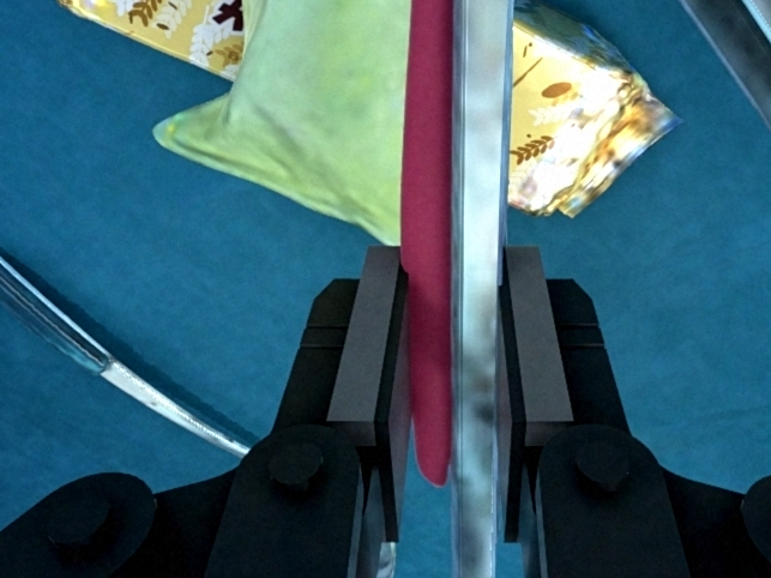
sideways alignment to the silver ladle located at (60, 333): 17.8 cm to the left.
the silver ladle located at (60, 333) forward distance from tips along the approach axis: 15.0 cm.
